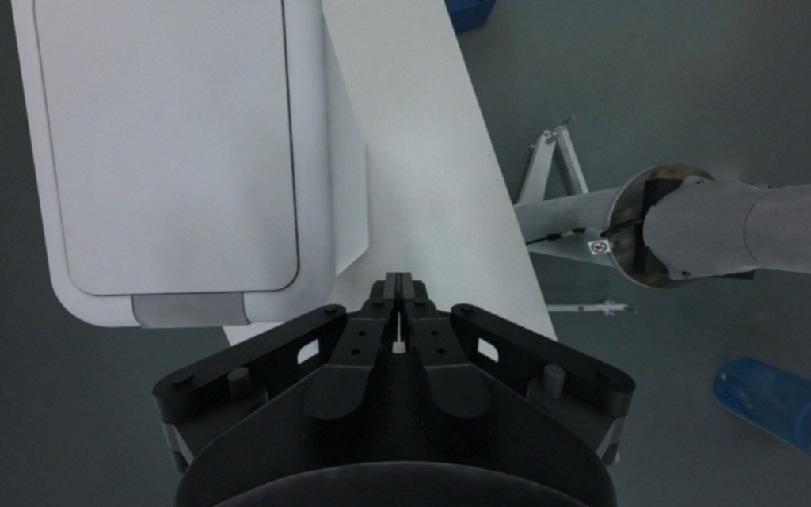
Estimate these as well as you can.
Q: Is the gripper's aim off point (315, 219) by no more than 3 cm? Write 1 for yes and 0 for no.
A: 0
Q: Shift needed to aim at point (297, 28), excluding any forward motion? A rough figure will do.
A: left 6 cm, then up 15 cm
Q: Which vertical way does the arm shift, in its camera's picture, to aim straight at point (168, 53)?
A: up
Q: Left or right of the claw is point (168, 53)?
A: left
